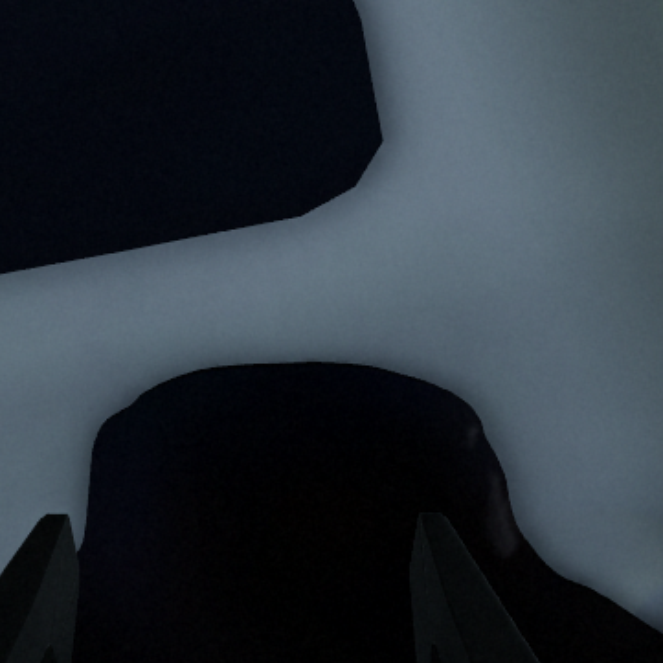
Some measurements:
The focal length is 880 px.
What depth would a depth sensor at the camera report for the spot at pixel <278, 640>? 258 millimeters
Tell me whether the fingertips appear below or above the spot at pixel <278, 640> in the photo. above
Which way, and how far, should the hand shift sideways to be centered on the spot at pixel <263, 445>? 3 millimeters to the right
